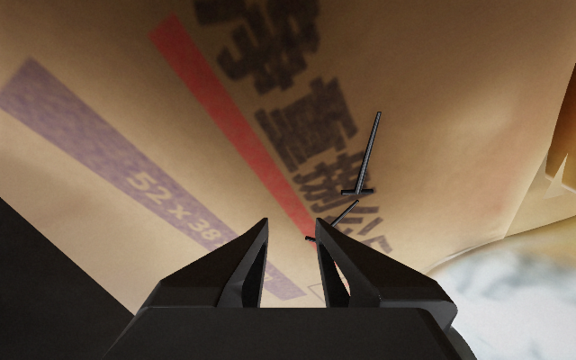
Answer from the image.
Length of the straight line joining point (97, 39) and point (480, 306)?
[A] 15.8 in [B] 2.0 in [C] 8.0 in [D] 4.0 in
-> A
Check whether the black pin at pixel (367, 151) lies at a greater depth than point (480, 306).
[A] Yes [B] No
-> B
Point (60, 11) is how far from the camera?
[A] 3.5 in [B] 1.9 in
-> A
